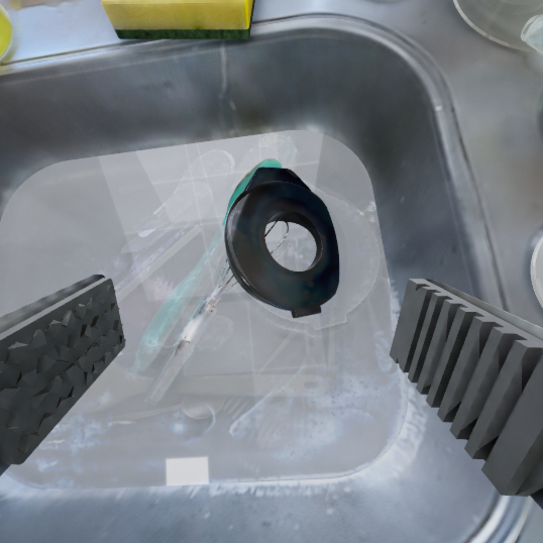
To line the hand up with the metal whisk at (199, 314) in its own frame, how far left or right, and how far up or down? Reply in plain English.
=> The sideways and vertical offset from the gripper's axis to the metal whisk at (199, 314) is 5.5 cm to the left and 7.2 cm down.
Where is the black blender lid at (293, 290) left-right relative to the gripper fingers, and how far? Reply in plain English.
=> Lining my fingers up with the black blender lid at (293, 290) takes a sideways move of 2.9 cm to the right.
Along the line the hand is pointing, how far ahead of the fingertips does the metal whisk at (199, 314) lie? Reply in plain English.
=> The remaining forward travel before the fingers are even with the metal whisk at (199, 314) is 14.4 cm.
